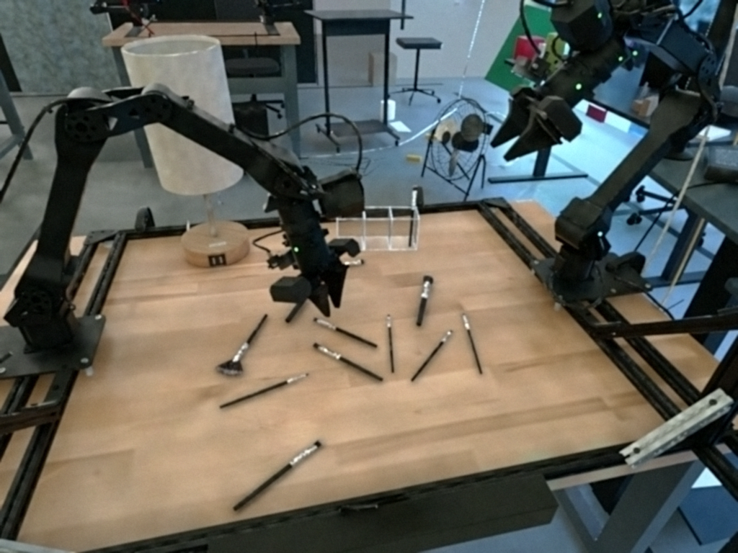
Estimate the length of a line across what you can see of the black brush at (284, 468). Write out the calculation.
Physical size ≈ 13.6 cm
Opposite edges: (233, 509), (322, 440)
Size in the image = √((322 - 233)² + (509 - 440)²) = 113 px
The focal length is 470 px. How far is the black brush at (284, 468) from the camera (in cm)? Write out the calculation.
Distance = focal length × physical size / size in the image = 470 × 13.6 / 113 = 56.6 cm
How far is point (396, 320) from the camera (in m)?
0.858
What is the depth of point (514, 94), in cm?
74.2
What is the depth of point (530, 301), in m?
0.915
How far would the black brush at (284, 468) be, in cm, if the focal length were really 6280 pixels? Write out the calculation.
Distance = focal length × physical size / size in the image = 6280 × 13.6 / 113 = 755.8 cm
